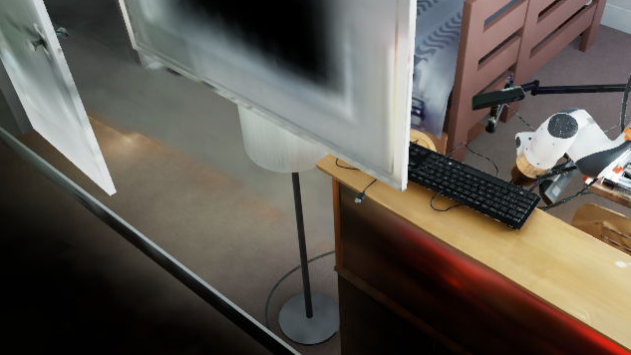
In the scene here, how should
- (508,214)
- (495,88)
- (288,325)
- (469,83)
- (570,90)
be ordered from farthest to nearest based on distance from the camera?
(495,88)
(469,83)
(288,325)
(570,90)
(508,214)

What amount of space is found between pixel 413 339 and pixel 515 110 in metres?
2.045

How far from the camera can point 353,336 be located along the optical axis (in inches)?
85.54

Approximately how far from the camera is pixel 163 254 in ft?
9.240

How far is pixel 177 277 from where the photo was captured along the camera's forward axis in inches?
112.74

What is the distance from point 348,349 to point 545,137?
3.561 feet

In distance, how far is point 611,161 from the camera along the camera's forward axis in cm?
155.1

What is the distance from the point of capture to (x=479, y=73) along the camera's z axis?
9.960 feet

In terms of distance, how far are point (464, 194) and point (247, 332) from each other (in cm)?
140.2

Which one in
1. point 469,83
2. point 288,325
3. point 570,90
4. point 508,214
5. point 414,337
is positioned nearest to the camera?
point 508,214

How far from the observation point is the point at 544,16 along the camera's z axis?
3326 mm

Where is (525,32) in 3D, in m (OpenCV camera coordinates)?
(1.017, -0.699, 3.196)

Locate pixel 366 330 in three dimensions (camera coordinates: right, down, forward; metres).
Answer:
(0.165, 0.496, 2.081)

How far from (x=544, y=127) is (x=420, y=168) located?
0.306m

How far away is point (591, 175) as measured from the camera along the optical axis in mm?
1580

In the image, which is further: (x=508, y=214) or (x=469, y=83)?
(x=469, y=83)

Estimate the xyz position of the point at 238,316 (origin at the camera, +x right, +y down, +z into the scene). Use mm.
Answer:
(-311, 564, 2606)

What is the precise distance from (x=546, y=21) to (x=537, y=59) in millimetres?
220

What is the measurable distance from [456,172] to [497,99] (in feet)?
1.725

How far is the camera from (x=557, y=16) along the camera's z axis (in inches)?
135.18

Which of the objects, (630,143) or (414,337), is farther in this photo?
(414,337)

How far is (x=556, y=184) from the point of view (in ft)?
5.447
